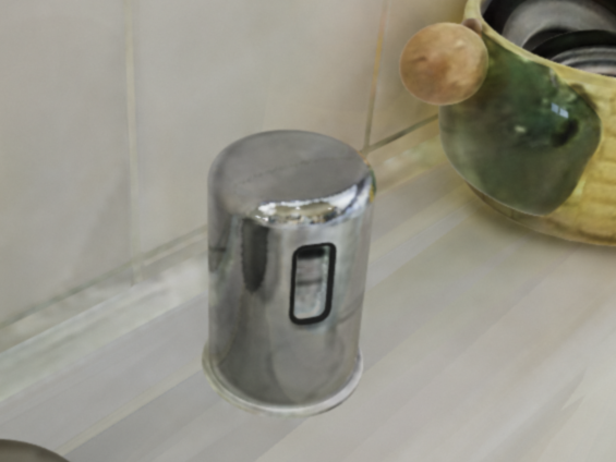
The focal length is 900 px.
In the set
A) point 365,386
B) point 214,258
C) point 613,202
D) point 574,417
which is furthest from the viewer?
point 613,202

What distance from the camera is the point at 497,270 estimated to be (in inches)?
11.97

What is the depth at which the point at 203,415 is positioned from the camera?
0.788ft

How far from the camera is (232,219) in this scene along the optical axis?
0.700 ft

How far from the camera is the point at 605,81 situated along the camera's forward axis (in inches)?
10.93

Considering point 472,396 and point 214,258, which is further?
point 472,396

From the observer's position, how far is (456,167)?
0.327 meters

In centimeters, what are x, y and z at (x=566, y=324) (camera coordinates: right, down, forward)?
(8.1, 2.9, 28.4)

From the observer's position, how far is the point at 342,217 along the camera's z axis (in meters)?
0.212

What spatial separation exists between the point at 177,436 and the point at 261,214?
6.7 centimetres

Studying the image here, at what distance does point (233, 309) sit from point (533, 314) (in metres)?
0.107

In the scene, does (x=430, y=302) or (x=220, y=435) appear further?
(x=430, y=302)

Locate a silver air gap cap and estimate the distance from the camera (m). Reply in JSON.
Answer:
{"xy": [276, 360], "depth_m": 0.232}

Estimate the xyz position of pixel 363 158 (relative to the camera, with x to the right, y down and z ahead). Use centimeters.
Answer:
(1.4, -1.8, 22.8)

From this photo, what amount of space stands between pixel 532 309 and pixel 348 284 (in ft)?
0.288

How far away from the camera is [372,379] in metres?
0.257

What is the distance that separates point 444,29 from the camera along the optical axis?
0.294 meters

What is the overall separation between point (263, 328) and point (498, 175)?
11.8cm

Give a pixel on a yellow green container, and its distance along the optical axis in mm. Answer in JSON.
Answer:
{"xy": [557, 119], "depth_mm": 285}
